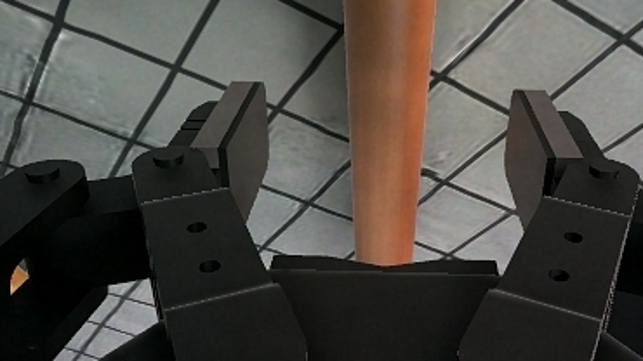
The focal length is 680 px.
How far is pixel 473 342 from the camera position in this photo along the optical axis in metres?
0.07

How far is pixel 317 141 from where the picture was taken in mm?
263

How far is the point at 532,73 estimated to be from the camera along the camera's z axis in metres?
0.22

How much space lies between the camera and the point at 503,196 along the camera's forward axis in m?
0.28

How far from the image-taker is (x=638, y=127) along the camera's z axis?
23.9 cm

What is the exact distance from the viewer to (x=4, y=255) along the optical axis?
0.320 feet

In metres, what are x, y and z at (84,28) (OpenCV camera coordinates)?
(-0.075, -0.049, 0.224)

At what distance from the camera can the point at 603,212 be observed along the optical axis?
0.296 feet

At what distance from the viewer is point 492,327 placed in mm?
67

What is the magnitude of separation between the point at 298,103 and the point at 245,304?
17.9 centimetres

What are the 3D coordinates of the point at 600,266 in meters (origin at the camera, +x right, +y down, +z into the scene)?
(0.034, 0.010, 0.080)

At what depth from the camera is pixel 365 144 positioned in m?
0.22

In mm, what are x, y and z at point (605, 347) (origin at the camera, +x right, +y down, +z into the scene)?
(33, 19, 76)

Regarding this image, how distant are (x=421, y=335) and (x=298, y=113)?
0.584 feet
